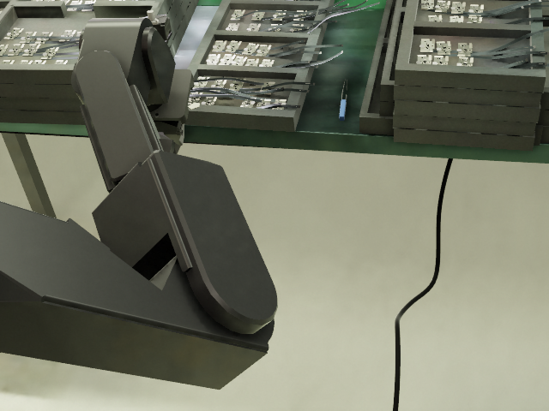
(1) Looking at this photo, what's the depth of the spot at pixel <67, 1>? Use a full sentence.
Solution: The distance from the camera to the spot at pixel <67, 1> comes out to 144 cm.
(2) Work out how far the circuit board @ <259, 104> is from the camera's viewpoint. Use a full sentence.
Solution: Looking through the camera, the circuit board @ <259, 104> is about 127 cm away.
(3) What depth does the camera see the spot at pixel <502, 86> at? Use a full sentence.
Solution: Along the camera's viewing axis, the spot at pixel <502, 86> is 108 cm out.
(4) What's the distance to the spot at pixel <309, 54> from the camera position? Use a full sentence.
Solution: The range from the camera to the spot at pixel <309, 54> is 134 cm.
(5) From where this photo was taken, how far away is the spot at pixel <228, 26>? Use a full sentence.
Solution: The depth at the spot at pixel <228, 26> is 146 cm.
(6) What is the depth value of the spot at pixel <155, 12>? Use a full sentence.
Solution: The distance between the lens and the spot at pixel <155, 12> is 133 cm.
(7) Estimate depth: the spot at pixel <280, 77>. Use a full sentence.
Solution: The depth of the spot at pixel <280, 77> is 132 cm.
(8) I'd like the distance from the camera to the spot at pixel <479, 137>. Use a full sentence.
Solution: The estimated depth of the spot at pixel <479, 137> from the camera is 115 cm.
